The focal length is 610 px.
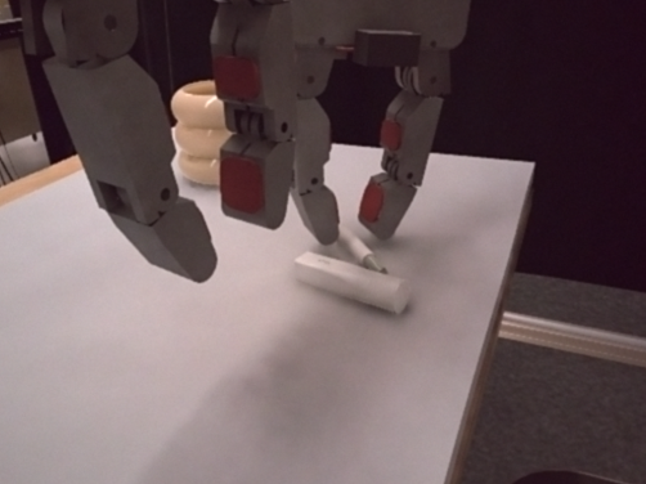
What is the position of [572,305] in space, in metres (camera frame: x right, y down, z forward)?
(0.627, 0.159, 1.578)

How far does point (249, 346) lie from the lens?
15.74 inches

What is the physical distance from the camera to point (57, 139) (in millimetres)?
1681

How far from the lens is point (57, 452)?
0.318 meters

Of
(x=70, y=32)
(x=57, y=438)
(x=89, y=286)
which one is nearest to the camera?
(x=70, y=32)

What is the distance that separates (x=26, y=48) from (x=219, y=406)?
21.4 cm

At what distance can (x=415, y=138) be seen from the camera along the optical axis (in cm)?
48.3

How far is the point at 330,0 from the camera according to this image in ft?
1.349

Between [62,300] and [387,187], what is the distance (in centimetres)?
26.9

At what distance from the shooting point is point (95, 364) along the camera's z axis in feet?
1.258

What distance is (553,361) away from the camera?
4.521ft

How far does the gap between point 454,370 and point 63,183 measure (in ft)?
1.635

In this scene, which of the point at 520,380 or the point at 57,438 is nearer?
the point at 57,438

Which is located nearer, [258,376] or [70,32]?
[70,32]

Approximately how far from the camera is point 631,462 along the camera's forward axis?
44.09 inches

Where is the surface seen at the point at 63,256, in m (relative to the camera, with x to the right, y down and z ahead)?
(-0.224, 0.013, 0.516)

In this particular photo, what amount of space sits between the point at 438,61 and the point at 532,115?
116.6 cm
